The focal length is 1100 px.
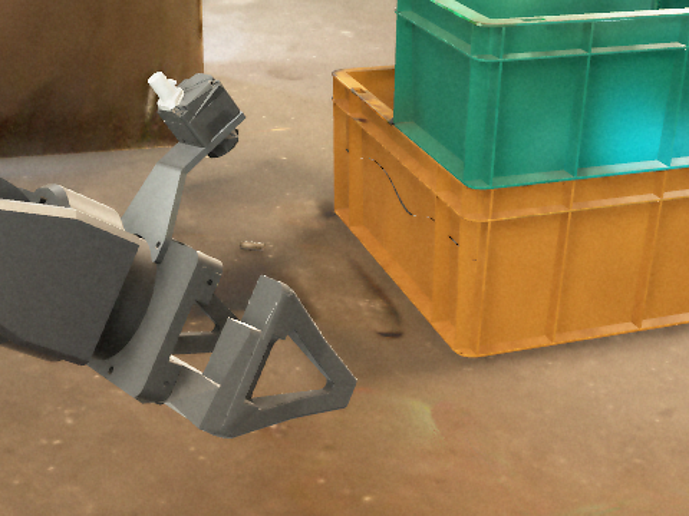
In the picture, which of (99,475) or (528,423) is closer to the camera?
(99,475)

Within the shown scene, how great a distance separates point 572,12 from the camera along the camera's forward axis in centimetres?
113.6

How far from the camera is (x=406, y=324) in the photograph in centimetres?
111.4

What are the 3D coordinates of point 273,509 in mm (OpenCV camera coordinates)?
(-54, 193, 842)

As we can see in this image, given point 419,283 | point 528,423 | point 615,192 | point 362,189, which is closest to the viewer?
point 528,423

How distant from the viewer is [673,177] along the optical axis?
1050 mm

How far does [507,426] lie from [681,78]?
13.75 inches

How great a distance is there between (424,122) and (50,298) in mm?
710

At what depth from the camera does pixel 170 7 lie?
1.492m

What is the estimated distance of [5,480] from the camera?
86.7 cm

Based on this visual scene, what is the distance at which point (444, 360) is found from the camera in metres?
1.051

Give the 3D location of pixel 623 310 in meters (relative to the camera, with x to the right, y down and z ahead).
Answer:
(0.281, 0.053, 1.104)

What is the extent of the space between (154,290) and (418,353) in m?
0.621

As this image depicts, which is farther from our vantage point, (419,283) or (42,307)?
(419,283)

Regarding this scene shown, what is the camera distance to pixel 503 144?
3.188 feet

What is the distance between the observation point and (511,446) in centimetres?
92.5

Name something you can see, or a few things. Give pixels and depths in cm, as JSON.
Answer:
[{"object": "yellow plastic crate", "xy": [567, 248], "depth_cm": 104.6}]

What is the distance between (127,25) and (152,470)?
787mm
